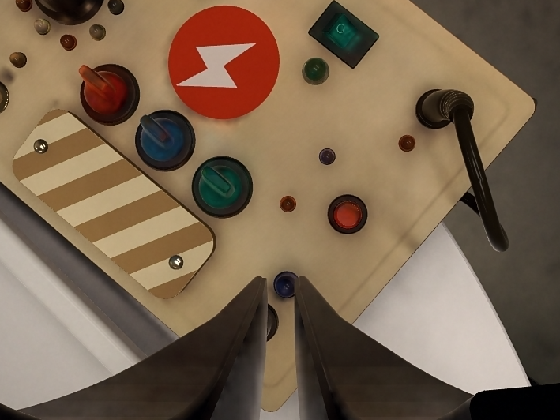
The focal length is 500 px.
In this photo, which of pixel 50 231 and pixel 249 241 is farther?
pixel 50 231

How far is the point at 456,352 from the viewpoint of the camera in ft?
0.676

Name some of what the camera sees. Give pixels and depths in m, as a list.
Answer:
- black cable plug [454,99]: 0.145 m

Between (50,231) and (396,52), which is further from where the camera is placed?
(50,231)

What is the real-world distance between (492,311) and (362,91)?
105 mm

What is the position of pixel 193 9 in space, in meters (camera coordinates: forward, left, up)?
(0.185, 0.032, 0.074)

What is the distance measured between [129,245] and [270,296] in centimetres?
5.6

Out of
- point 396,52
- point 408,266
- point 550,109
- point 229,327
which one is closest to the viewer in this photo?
point 229,327

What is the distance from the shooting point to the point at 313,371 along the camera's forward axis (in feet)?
0.215

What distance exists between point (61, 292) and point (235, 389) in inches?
5.71

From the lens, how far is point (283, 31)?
182mm

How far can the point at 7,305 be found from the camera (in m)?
0.222

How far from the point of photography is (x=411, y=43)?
17.7cm

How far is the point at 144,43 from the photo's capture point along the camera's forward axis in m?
0.187

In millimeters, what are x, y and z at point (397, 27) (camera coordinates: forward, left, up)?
(177, -42, 65)

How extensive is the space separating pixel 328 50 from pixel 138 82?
0.235 feet

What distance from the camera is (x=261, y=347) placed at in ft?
0.343

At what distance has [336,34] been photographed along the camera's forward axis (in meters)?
0.175
